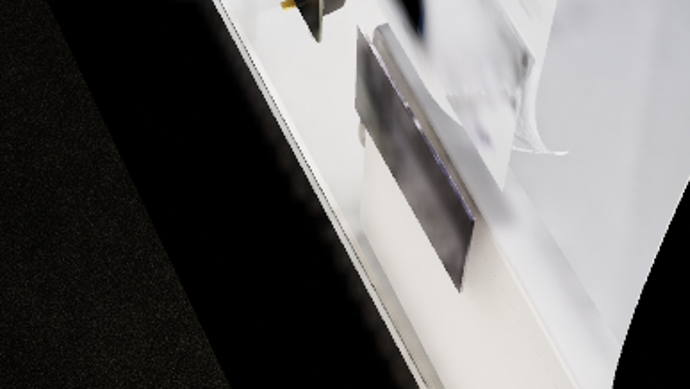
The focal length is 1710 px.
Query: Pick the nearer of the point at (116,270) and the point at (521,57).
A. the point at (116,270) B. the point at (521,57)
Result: B
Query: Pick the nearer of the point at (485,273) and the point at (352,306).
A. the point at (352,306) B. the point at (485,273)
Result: B
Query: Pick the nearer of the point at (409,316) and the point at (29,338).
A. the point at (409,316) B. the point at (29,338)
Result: A
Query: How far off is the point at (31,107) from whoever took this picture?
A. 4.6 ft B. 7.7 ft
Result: B
